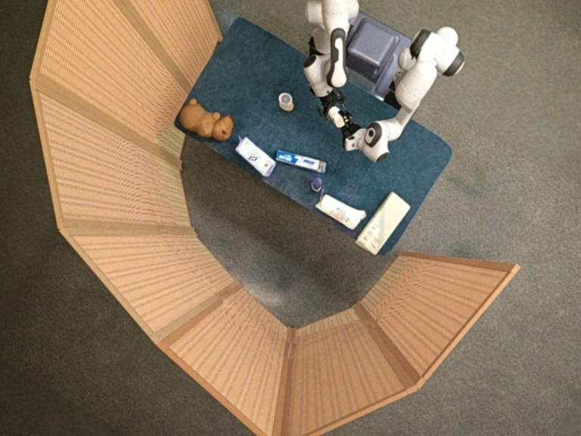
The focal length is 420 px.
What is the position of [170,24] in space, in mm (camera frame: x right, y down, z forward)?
(-652, -1052, 2283)

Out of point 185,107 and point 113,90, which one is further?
point 185,107

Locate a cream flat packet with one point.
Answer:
(341, 210)

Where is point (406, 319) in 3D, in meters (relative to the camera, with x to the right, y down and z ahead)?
(0.511, 0.448, 1.847)

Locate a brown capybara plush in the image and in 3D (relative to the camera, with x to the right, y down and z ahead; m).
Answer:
[195,121], at (-0.494, -0.502, 2.184)

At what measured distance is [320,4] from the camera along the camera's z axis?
190.6cm

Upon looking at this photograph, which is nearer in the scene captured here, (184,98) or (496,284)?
(496,284)

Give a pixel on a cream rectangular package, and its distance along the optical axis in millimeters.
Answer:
(377,228), 2191 millimeters

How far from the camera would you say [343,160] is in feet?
7.469

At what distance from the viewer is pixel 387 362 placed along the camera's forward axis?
1.625 metres

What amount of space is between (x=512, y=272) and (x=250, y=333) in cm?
132.4

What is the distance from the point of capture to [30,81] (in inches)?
54.28

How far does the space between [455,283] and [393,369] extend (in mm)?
422

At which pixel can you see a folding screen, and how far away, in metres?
(122, 225), 1.829 metres

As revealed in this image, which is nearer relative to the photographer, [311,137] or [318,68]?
[318,68]

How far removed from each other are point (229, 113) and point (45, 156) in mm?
1104

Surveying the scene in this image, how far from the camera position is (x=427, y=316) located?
167.0 centimetres

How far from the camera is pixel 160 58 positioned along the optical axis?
90.63 inches

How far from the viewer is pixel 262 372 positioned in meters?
1.812

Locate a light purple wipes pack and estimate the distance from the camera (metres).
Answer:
(256, 156), 2.188 metres

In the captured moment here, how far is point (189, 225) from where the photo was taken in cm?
298.7

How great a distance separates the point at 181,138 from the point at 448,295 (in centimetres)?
210.8
